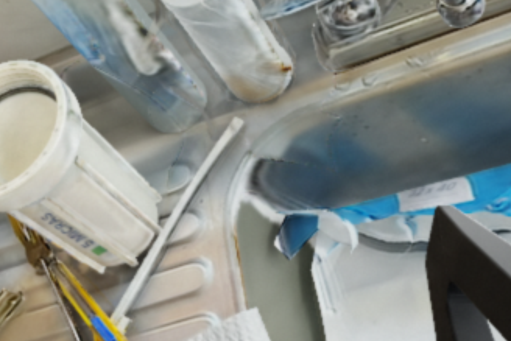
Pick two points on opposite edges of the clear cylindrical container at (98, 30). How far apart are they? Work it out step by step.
Physical span ≈ 6.0 cm
Opposite edges: (76, 48), (136, 1)
Apparent span = √((136 − 76)² + (48 − 1)²) = 76 px
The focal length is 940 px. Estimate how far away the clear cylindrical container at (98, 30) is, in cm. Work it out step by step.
Depth = focal length × physical span ÷ apparent span = 940 × 6.0 ÷ 76 = 74.2 cm
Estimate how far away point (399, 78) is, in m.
0.763
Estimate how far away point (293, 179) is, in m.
0.848
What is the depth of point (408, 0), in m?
0.759
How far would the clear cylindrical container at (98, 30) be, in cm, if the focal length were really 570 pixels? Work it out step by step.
Depth = focal length × physical span ÷ apparent span = 570 × 6.0 ÷ 76 = 45.0 cm
